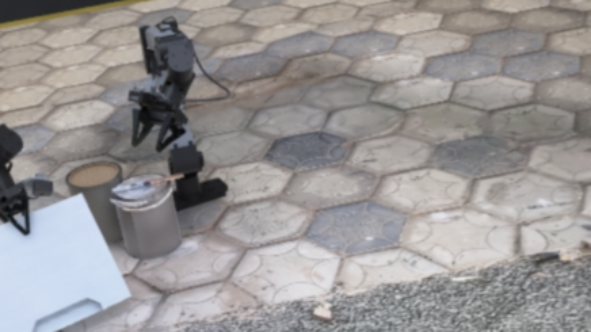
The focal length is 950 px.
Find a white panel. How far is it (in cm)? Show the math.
Pixel: (2, 283)
Opposite edges: (24, 235), (66, 326)
Size in pixels = √((66 − 24)² + (326 − 235)²) = 100 px
Actual size ≈ 21.4 cm
Distance = focal length × actual size / size in pixels = 950 × 21.4 / 100 = 203.3 cm
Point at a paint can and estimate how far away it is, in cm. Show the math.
Pixel: (141, 231)
Opposite edges: (120, 227), (176, 216)
Size in pixels = √((176 − 120)² + (227 − 216)²) = 57 px
Actual size ≈ 13.4 cm
Distance = focal length × actual size / size in pixels = 950 × 13.4 / 57 = 223.3 cm
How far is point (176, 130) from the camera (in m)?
2.086
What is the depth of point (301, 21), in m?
3.680
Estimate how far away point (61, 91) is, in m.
3.420
